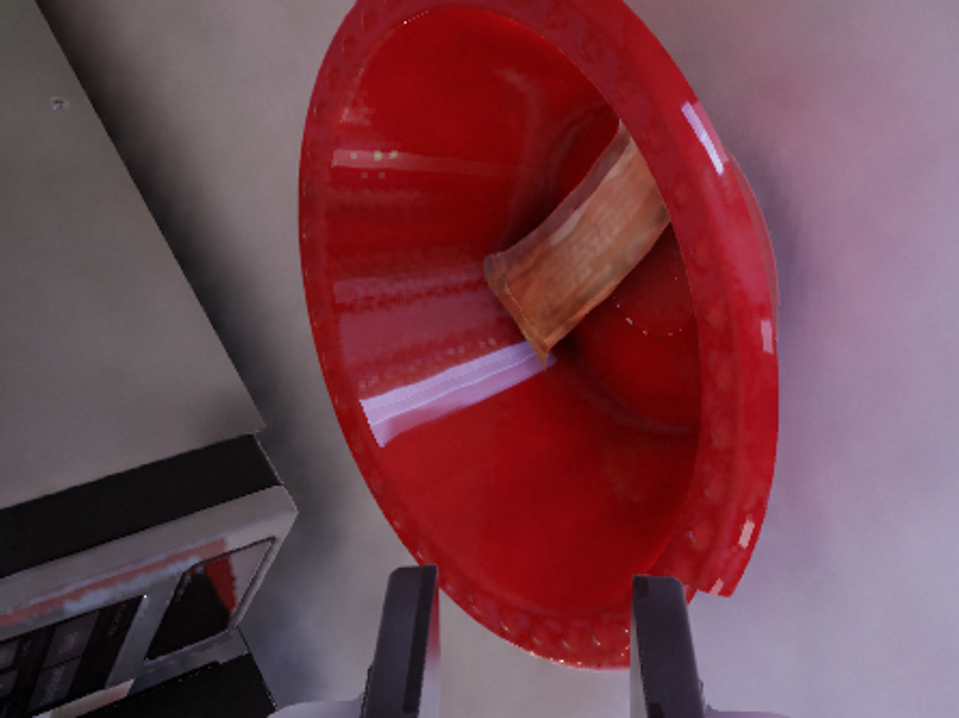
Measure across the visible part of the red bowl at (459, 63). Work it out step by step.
True span ≈ 14.1 cm
Opposite edges: (357, 0), (714, 595)
Apparent span = √((714 − 357)² + (595 − 0)²) = 694 px
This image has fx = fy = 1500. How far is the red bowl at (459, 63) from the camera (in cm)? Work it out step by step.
Distance = focal length × true span ÷ apparent span = 1500 × 14.1 ÷ 694 = 30.5 cm
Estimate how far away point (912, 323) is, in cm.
28.0
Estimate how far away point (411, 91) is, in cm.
33.0
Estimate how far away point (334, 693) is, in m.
0.500
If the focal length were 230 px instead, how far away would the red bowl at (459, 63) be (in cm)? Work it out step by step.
Distance = focal length × true span ÷ apparent span = 230 × 14.1 ÷ 694 = 4.7 cm
